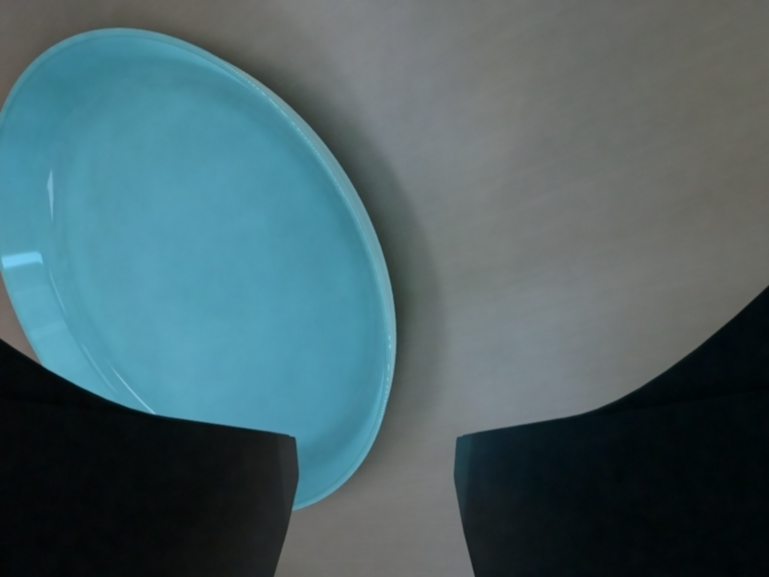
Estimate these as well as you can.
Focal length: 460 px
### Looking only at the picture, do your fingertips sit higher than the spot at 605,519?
Yes.

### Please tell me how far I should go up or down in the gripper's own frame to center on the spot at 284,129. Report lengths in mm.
Up by 64 mm.

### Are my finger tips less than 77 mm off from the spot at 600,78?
No.

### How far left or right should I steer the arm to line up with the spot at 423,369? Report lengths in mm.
Right by 15 mm.

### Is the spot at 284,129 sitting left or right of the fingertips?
Left.

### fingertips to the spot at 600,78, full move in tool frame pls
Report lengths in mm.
Right by 55 mm, up by 77 mm, forward by 44 mm.

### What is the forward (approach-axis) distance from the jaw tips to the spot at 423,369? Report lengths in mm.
About 57 mm.

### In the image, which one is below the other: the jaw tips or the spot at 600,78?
The jaw tips.

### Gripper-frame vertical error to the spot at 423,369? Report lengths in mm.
Down by 14 mm.

